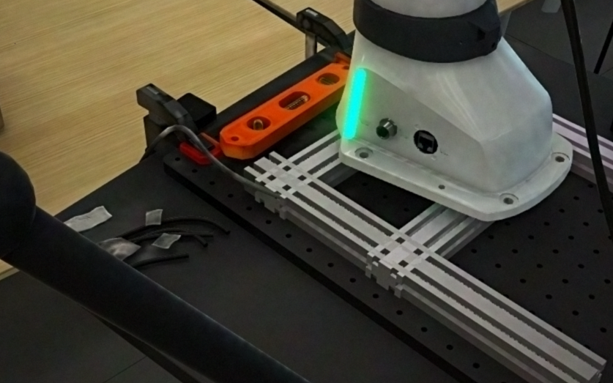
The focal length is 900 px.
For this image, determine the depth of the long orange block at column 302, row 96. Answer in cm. About 93.4 centimetres.
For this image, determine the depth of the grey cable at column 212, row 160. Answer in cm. About 84.0 centimetres.
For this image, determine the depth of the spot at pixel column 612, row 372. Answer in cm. About 68.4 centimetres.
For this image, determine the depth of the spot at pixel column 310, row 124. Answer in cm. About 92.2 centimetres.
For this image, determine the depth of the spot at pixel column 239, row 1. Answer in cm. About 139.2 centimetres.
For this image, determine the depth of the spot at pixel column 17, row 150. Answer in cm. About 110.0 centimetres.
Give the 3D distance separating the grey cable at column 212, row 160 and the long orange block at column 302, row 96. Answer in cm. About 14.4 centimetres.
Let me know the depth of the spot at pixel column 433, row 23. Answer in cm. About 71.9 centimetres.
